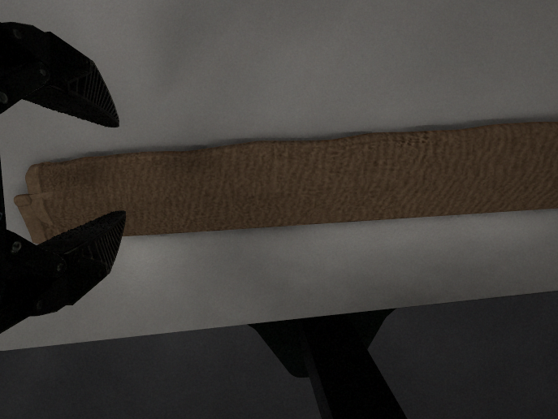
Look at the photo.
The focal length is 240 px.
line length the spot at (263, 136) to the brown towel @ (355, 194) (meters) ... 0.10
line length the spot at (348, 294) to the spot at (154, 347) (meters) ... 1.37
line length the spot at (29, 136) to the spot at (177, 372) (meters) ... 1.54
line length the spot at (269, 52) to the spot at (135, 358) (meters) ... 1.63
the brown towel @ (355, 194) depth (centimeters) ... 25
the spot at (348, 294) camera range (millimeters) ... 315
